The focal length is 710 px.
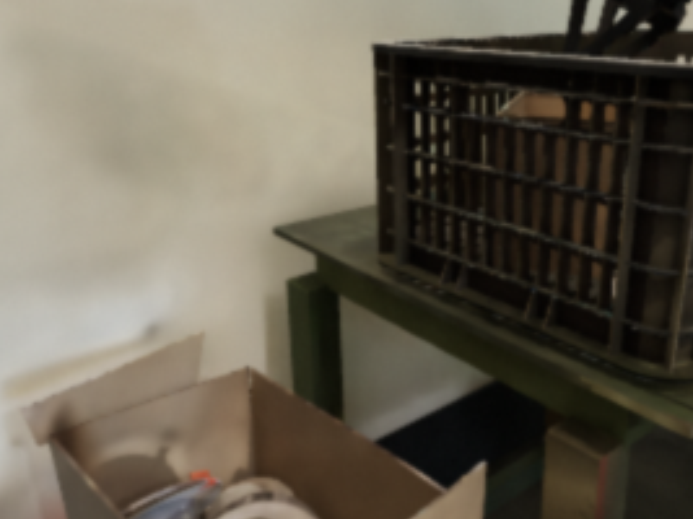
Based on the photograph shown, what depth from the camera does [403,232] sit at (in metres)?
0.633

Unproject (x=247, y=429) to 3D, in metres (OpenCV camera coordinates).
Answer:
(-0.096, 0.171, 0.760)

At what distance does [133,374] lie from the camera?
26.36 inches

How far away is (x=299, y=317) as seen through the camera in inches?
30.90

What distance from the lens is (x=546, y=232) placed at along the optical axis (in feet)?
1.661

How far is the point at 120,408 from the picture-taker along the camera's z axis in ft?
2.203

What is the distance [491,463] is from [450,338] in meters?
0.684

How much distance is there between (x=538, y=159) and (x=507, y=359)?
0.529ft

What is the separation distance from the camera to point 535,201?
21.65 inches

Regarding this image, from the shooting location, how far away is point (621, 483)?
1.648 feet

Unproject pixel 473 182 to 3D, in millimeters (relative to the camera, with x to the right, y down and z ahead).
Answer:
(104, -62, 554)

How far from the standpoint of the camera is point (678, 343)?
0.455 m

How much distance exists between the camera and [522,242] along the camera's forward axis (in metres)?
0.528

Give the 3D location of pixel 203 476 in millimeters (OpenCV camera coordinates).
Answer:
(-127, 199, 697)

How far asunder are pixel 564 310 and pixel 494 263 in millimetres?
85

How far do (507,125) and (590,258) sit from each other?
0.375 ft
